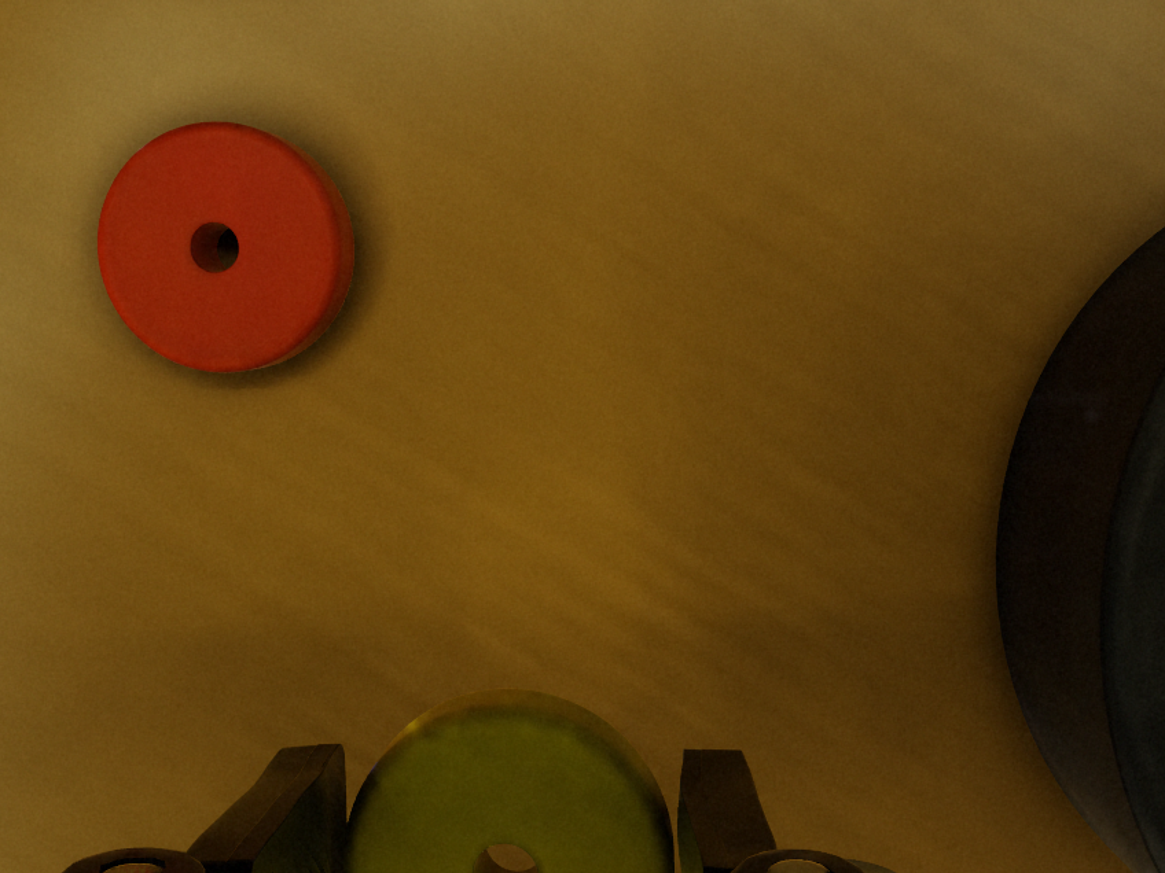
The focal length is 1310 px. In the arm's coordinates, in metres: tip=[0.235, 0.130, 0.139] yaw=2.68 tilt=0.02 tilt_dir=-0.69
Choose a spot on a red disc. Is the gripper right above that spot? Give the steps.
Red disc: at (208, 321)
Spot straight below the gripper: (550, 704)
Gap right in the picture: about -0.050 m
Gap up in the picture: about 0.059 m
Picture right, in the arm's axes = (cos(yaw), sin(yaw)) = (cos(2.68), sin(2.68)) = (-0.895, 0.445)
Picture up, in the arm's axes = (-sin(yaw), cos(yaw)) = (-0.445, -0.895)
Move = gap right * picture right + gap up * picture up = -0.050 * (-0.895, 0.445) + 0.059 * (-0.445, -0.895) = (0.018, -0.075) m
Goal = tip + move = (0.235, 0.130) + (0.018, -0.075) = (0.253, 0.055) m
Distance to move = sqrt(0.018^2 + (-0.075)^2) = 0.077 m
Lined up (within 0.02 m)? 0.077 >= 0.02, so no
